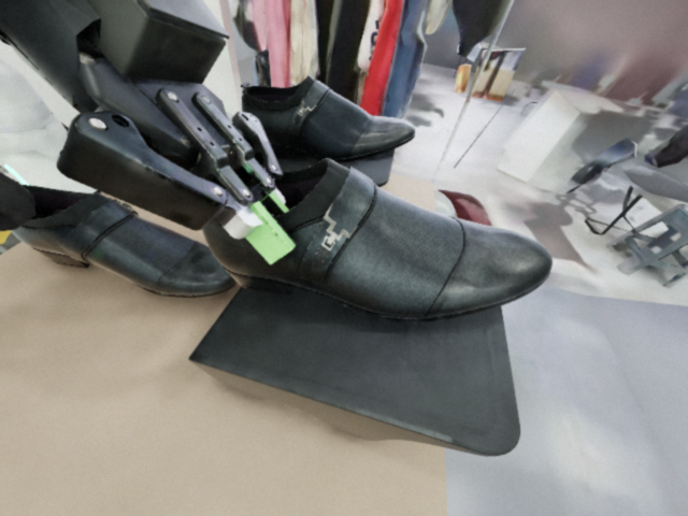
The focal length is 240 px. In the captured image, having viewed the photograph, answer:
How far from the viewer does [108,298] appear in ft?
1.007

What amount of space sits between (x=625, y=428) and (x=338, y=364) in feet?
5.598

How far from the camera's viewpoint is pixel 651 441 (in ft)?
3.533

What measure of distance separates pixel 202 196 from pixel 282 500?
0.252m

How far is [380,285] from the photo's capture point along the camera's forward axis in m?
0.171

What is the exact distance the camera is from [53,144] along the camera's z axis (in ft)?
1.644

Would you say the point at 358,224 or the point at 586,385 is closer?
the point at 358,224

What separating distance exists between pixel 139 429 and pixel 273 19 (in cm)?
136.9

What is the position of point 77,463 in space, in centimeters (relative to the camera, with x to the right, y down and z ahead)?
(-22.6, 17.5, 20.8)

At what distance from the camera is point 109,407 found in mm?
235

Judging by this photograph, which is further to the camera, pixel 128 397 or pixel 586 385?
pixel 586 385

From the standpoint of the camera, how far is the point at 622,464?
1.007 m

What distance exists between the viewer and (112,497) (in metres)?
0.197

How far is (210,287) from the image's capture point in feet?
0.981

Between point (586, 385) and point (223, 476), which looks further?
point (586, 385)

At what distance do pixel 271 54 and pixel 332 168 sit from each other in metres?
1.279

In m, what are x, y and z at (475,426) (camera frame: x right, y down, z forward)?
(0.082, 0.104, 0.151)
